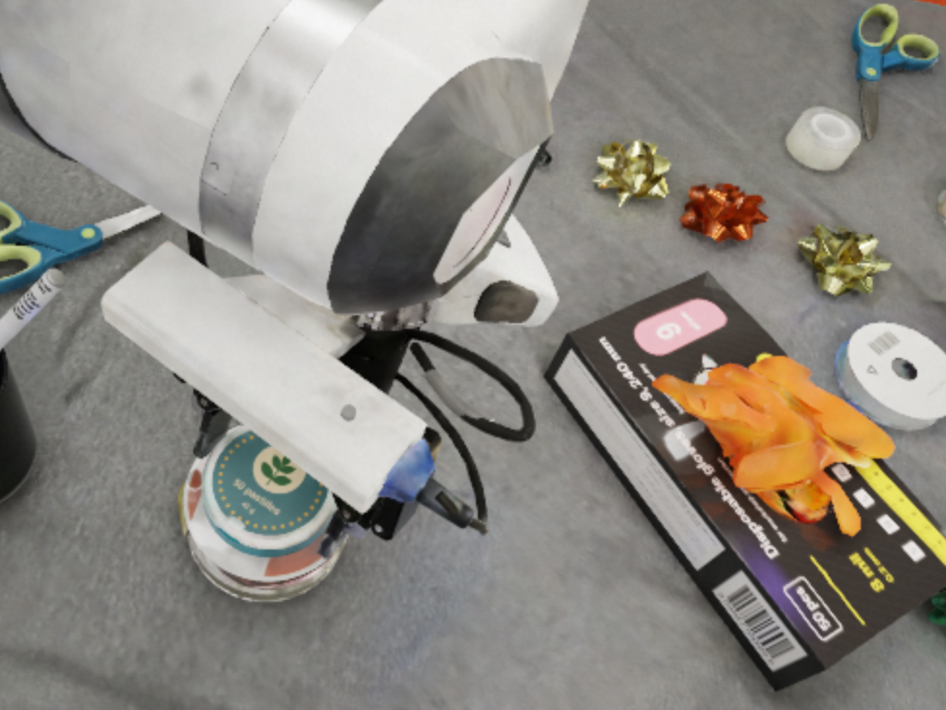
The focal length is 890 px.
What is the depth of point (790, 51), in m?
0.885
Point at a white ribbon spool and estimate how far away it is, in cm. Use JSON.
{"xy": [877, 364], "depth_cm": 65.1}
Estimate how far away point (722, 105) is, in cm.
82.8
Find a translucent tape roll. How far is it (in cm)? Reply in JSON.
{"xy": [817, 147], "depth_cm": 77.5}
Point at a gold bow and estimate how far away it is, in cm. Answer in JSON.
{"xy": [643, 171], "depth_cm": 74.4}
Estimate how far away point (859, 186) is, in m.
0.785
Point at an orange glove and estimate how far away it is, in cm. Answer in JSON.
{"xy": [792, 413], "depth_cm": 52.7}
